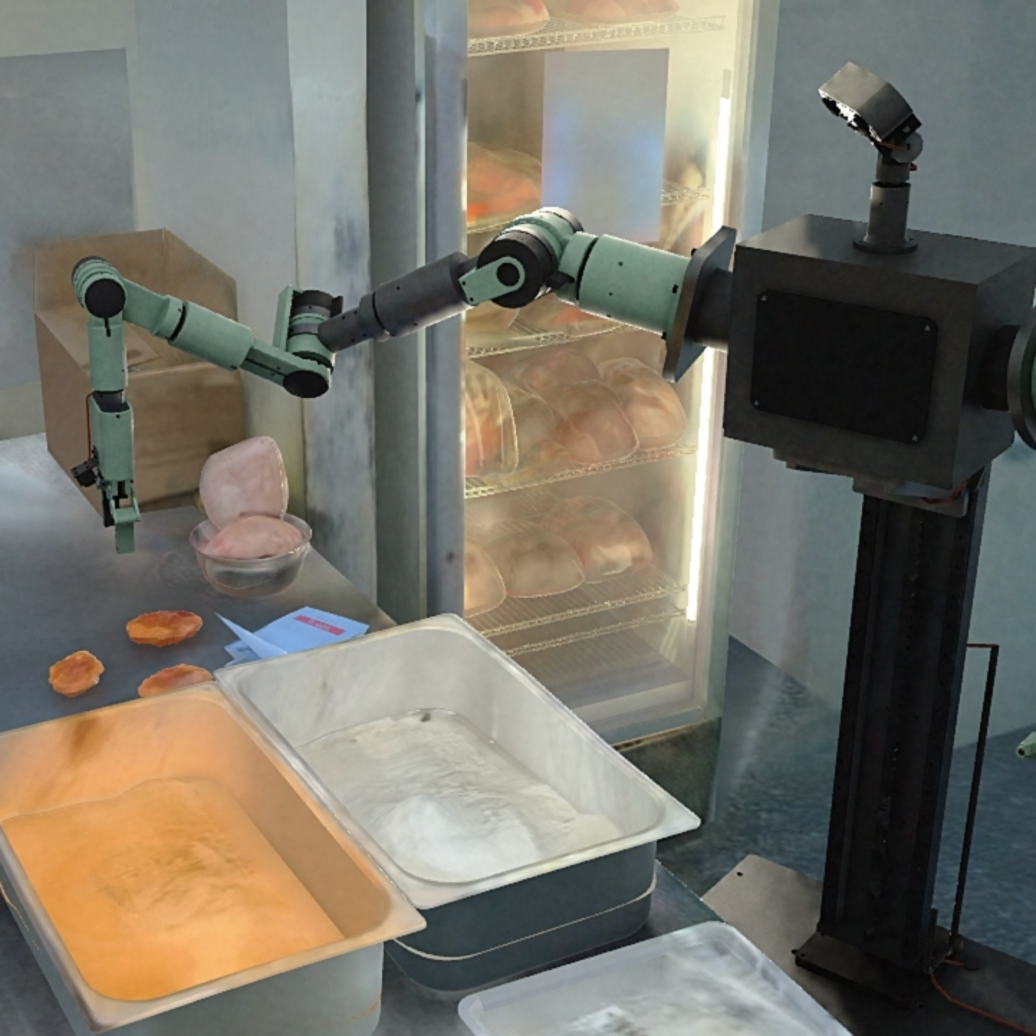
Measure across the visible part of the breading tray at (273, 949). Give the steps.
Real span ≈ 32.8 cm
Opposite edges: (34, 956), (325, 803)
Span in the image = √((325 - 34)² + (956 - 803)²) = 329 px
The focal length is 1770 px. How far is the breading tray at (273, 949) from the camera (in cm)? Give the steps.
Distance = focal length · real span / span in the image = 1770 · 32.8 / 329 = 176.5 cm
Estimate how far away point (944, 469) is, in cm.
185.7
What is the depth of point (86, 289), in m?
2.19
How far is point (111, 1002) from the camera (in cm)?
155.3
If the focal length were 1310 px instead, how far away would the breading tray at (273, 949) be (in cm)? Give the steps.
Distance = focal length · real span / span in the image = 1310 · 32.8 / 329 = 130.6 cm
